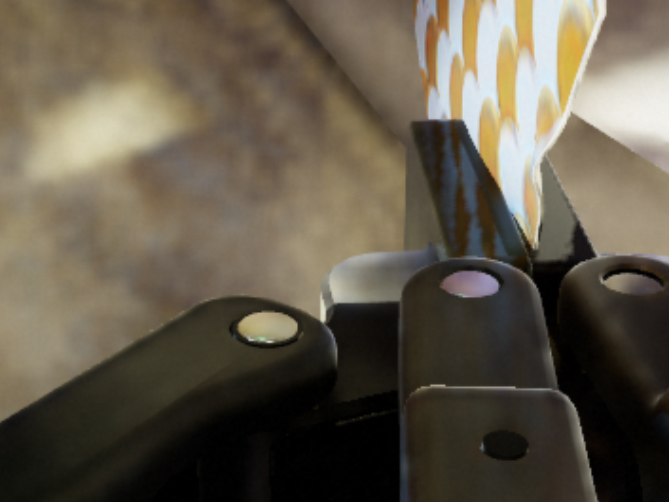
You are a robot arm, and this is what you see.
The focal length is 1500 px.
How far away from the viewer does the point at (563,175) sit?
The point at (563,175) sits about 0.220 m away.
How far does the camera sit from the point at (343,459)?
I'd estimate 0.123 m.
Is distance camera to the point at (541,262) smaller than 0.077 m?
no
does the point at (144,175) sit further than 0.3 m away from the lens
no
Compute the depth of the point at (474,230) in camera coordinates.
0.143 m from the camera.
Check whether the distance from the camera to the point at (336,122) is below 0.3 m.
yes
